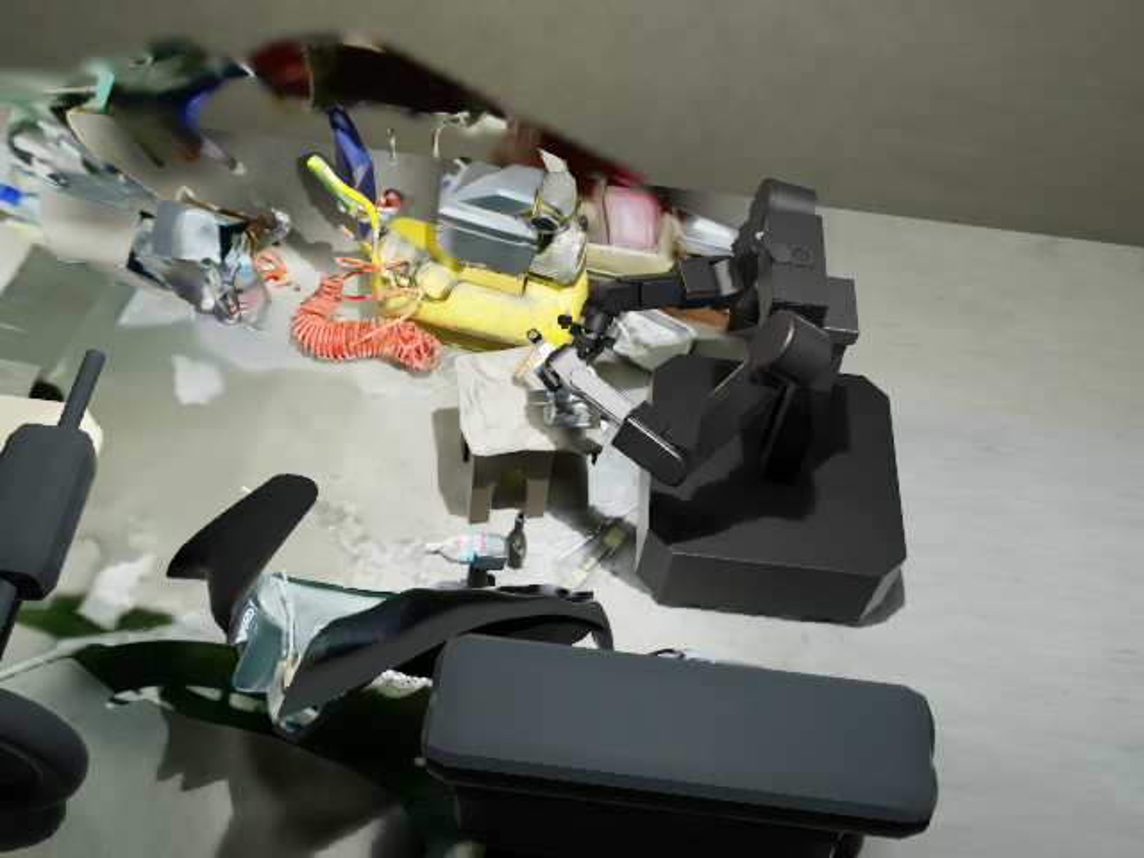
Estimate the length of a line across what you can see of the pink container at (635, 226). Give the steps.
Physical size ~ 15.7 cm
Edge pixels: (602, 211), (657, 218)
Size in the image = sqrt((657 - 602)**2 + (218 - 211)**2) = 55 px
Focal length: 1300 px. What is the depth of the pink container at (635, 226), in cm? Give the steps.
Distance from the camera = focal length * physical size / size in the image = 1300 * 15.7 / 55 = 371.1 cm
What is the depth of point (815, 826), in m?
2.178
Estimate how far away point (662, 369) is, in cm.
328.0
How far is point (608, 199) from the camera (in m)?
3.691
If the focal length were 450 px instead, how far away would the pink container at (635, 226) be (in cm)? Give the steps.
Distance from the camera = focal length * physical size / size in the image = 450 * 15.7 / 55 = 128.5 cm
